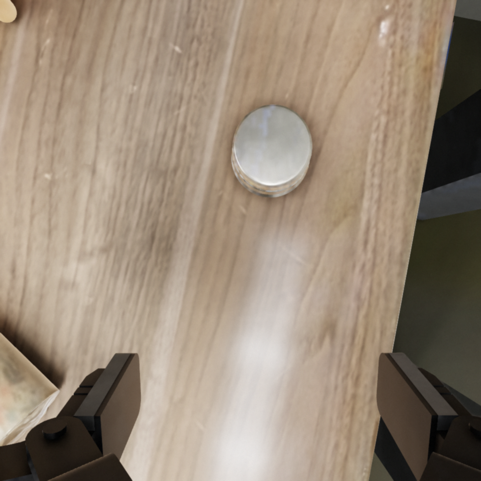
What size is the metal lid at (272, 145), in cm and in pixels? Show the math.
Physical span ≈ 4.4 cm
Endpoints: (262, 196), (280, 105)
Span in the image = √((280 - 262)² + (196 - 105)²) = 93 px
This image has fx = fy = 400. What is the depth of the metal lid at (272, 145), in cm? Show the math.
Depth = focal length · physical span / span in the image = 400 · 4.4 / 93 = 18.9 cm
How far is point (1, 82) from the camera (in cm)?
20.7
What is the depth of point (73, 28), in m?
0.208
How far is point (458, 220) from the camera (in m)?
1.075
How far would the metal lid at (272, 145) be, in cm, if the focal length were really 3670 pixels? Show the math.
Depth = focal length · physical span / span in the image = 3670 · 4.4 / 93 = 173.6 cm
